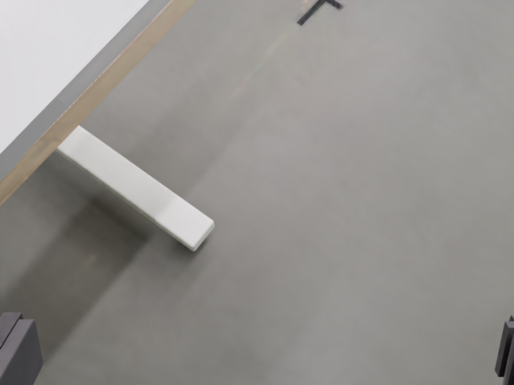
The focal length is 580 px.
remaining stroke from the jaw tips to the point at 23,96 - 0.29 m
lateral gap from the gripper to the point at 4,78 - 0.17 m left
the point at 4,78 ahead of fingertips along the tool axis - 0.30 m
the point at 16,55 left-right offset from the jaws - 0.17 m left
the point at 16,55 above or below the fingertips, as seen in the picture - above
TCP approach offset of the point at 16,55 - 0.31 m
